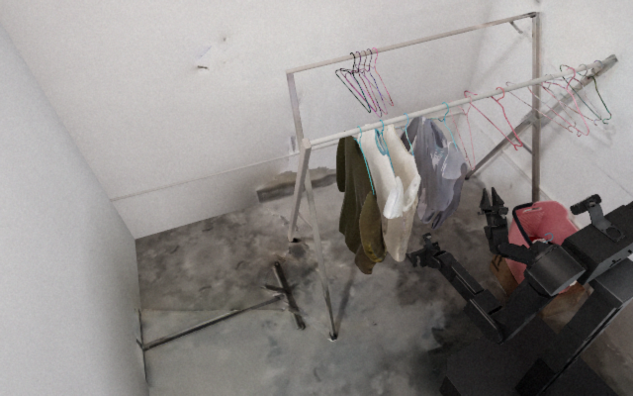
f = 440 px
Prompt: What's the z-distance of the point at (506, 290) from the camera?
[1] 2.58 m [2] 5.10 m [3] 10.07 m
Response: [1] 2.58 m

Prompt: How far away does the olive garment at pixel (365, 228) sit from the point where this was shot?
[1] 1.23 m [2] 1.75 m
Response: [2] 1.75 m

Prompt: Depth reading at the point at (544, 227)?
[1] 3.95 m [2] 2.47 m
Response: [2] 2.47 m

Prompt: Ranking the point at (538, 221) and the metal clothes rack at pixel (304, 145) by distance from the camera, which comes out farther?
[1] the metal clothes rack at pixel (304, 145) [2] the point at (538, 221)
Response: [2] the point at (538, 221)

Prompt: how far is it the metal clothes rack at pixel (304, 145) to the olive garment at pixel (365, 228)
[1] 0.13 m [2] 0.08 m [3] 0.42 m [4] 0.24 m
Response: [3] 0.42 m

Prompt: Tell me the distance between the camera and the point at (368, 243).
[1] 0.86 m [2] 8.16 m [3] 1.82 m [4] 3.85 m
Response: [3] 1.82 m

Prompt: Work out how far the point at (407, 44) is from the camera's viewpoint.
[1] 2.04 m [2] 2.93 m [3] 0.99 m [4] 1.42 m
Response: [1] 2.04 m

